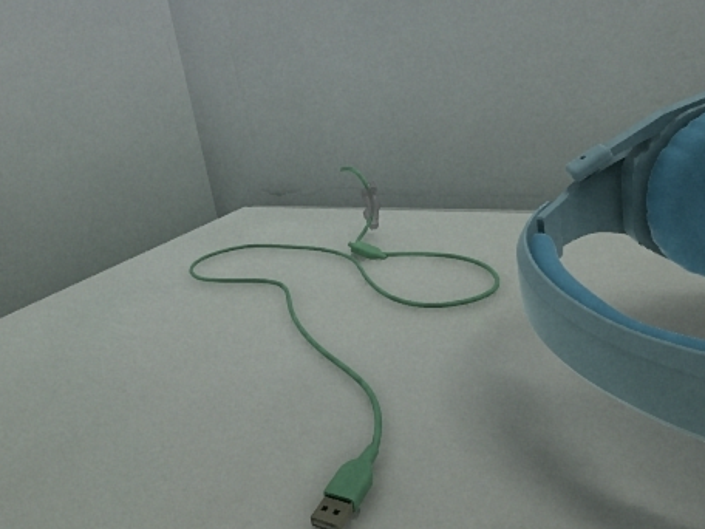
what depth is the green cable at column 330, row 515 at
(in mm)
roughly 214 millimeters

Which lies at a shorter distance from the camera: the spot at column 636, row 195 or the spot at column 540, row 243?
the spot at column 540, row 243

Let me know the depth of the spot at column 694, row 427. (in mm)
roughly 169 millimeters

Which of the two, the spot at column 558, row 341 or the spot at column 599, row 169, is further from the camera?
the spot at column 599, row 169

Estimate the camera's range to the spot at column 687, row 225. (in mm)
roughly 263 millimeters

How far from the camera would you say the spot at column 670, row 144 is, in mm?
roughly 261 millimeters

